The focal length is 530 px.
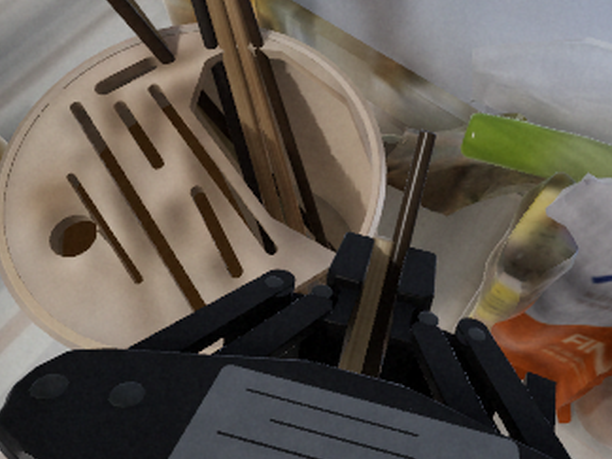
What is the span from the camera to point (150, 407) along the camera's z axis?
0.08 meters

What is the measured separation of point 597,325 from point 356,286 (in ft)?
0.71

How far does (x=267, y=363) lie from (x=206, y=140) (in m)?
0.15

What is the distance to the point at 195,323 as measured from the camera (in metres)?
0.10

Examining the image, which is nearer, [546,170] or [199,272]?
[199,272]

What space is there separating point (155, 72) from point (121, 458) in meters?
0.20

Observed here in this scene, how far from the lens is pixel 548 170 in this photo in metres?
0.27

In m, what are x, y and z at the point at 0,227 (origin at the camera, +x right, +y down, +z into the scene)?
(-0.111, -0.002, 0.214)

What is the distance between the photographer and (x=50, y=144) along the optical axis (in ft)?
0.74

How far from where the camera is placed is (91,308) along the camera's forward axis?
0.20m

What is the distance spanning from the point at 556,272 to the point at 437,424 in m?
0.19

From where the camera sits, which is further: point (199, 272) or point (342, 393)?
point (199, 272)

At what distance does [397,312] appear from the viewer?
0.365 feet

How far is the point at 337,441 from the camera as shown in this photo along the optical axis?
0.248ft

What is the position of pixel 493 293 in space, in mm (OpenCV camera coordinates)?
(101, 34, 273)

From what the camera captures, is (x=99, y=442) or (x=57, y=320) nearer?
(x=99, y=442)

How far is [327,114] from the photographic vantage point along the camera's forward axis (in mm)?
263

